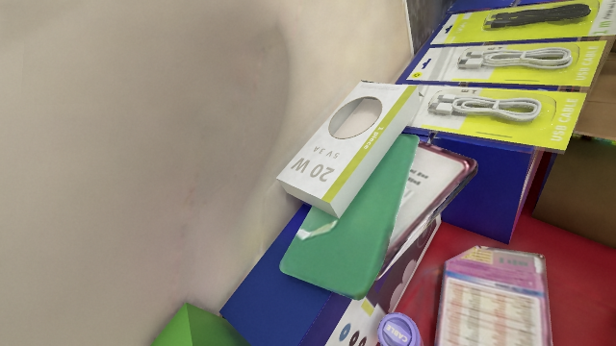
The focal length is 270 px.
- the cable packaging at (x=552, y=116) camera range: 27.5 cm
- viewer distance to the green rounded slab at (x=346, y=266): 23.0 cm
- direct distance the cable packaging at (x=552, y=116)–the green rounded slab at (x=346, y=266): 26.1 cm
- the spot at (x=461, y=314) vs the spot at (x=398, y=101) closest: the spot at (x=398, y=101)
